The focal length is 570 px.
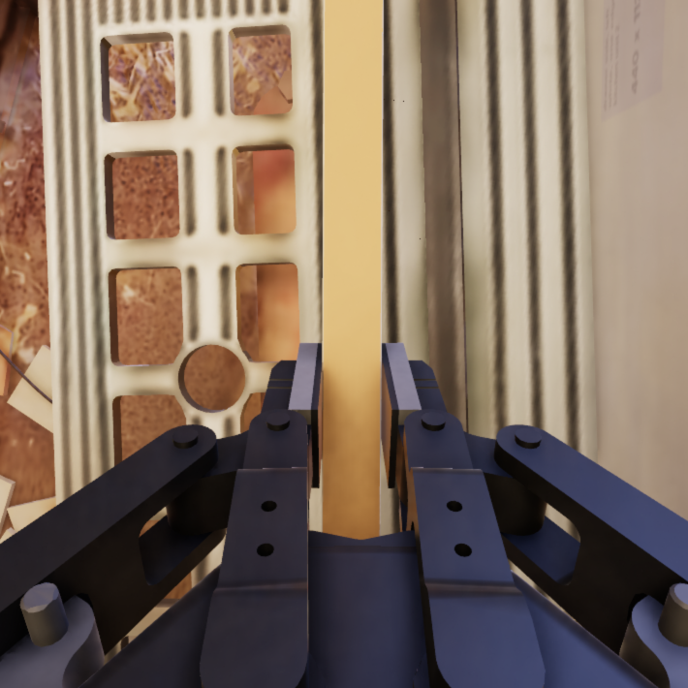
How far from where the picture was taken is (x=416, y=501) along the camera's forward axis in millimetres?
91

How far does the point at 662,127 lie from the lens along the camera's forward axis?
0.20 metres

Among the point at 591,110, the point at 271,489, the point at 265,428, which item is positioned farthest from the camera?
the point at 591,110

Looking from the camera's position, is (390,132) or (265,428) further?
(390,132)

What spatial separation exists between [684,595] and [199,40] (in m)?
0.29

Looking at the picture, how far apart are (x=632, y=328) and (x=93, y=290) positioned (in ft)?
0.80

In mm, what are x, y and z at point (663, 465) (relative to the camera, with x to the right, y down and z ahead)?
(115, 44, 207)

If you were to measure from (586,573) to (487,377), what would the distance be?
17.4cm

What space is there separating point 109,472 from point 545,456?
0.08 meters

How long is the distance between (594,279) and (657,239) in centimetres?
5.9

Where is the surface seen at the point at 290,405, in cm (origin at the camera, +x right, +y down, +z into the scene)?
(-1.2, 1.4, 12.8)

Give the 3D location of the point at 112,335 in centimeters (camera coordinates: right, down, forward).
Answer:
(-11.5, -0.4, 28.2)

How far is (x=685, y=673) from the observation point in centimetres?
7.9

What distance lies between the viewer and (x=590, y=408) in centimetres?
26.9

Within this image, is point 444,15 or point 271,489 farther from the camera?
point 444,15

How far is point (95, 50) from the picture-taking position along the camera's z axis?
275 mm

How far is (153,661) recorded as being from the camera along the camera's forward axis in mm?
73

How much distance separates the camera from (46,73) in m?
0.28

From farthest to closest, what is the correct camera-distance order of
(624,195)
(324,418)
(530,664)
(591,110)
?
(591,110) → (624,195) → (324,418) → (530,664)

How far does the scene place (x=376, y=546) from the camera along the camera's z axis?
0.09 m

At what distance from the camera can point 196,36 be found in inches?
10.72

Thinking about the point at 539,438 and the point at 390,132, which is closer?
the point at 539,438
